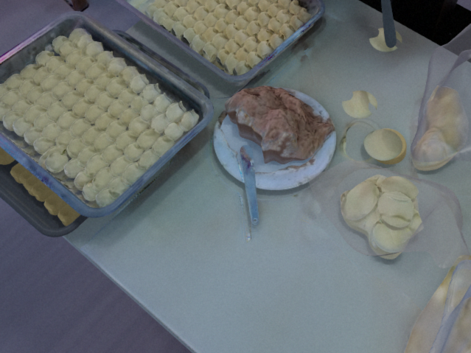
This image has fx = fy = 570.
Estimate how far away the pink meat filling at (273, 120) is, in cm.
104.1
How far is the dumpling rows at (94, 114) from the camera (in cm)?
107.5
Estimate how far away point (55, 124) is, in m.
1.004
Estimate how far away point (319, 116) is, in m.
1.081
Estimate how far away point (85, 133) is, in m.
0.992
